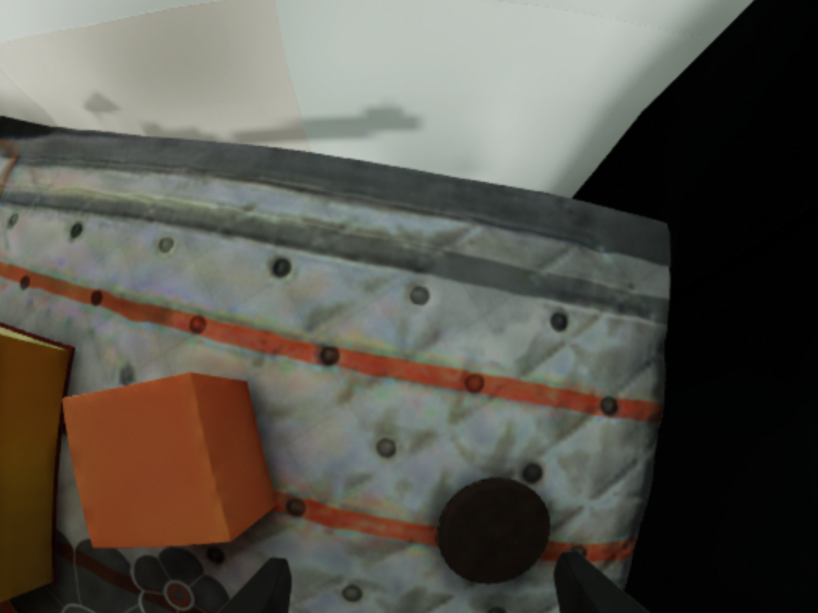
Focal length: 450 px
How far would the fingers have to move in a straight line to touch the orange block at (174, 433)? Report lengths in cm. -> 8.8 cm
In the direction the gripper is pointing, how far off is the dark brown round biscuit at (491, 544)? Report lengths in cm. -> 5.3 cm
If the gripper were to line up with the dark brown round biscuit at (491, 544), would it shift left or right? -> Right
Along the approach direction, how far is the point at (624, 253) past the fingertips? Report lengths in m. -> 0.126 m
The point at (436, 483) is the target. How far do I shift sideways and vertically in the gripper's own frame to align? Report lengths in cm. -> Right 1.0 cm, down 3.4 cm
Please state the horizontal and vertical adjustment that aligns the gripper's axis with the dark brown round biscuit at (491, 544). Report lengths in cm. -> Right 3.1 cm, down 5.1 cm
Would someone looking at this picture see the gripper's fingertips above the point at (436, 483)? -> Nope
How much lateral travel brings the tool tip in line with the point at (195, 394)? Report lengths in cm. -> Left 7.1 cm
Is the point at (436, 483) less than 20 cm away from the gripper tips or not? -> Yep
